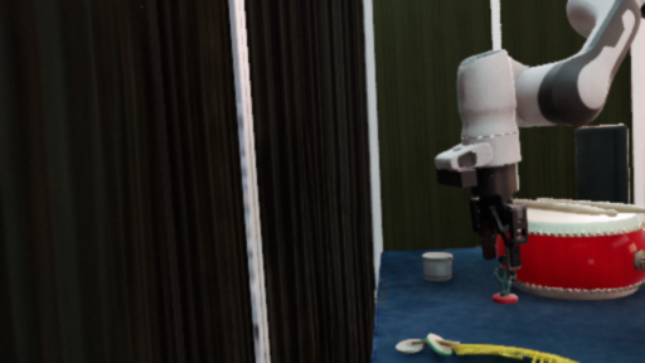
Q: Say whether the white lidded jar near (437, 272) is located less than 5 ft from the camera that shot this.
A: Yes
Q: distance camera the surface at (588, 63)
Answer in feet.
A: 2.5 ft
Q: So how far away from us is the wooden drumstick near (534, 203) in this picture (feet)?
A: 3.3 ft
